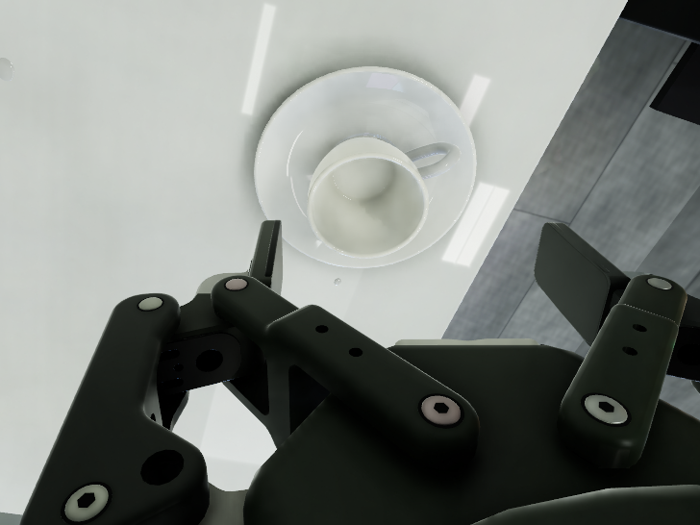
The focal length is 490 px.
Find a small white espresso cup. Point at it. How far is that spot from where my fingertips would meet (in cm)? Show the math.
Where the fingertips would meet: at (406, 232), depth ≈ 17.4 cm
Small white espresso cup: at (356, 221), depth ≈ 28.8 cm
Ahead = object depth - fingertip depth = 28.8 - 17.4 = 11.4 cm
Right of the fingertips ≈ -1.1 cm
Down from the fingertips ≈ -0.2 cm
Distance = sqrt(ahead^2 + right^2 + down^2) = sqrt(11.4^2 + (-1.1)^2 + (-0.2)^2) = 11.5 cm
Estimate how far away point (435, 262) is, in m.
0.338
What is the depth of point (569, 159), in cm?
129.5
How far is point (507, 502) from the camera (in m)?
0.068
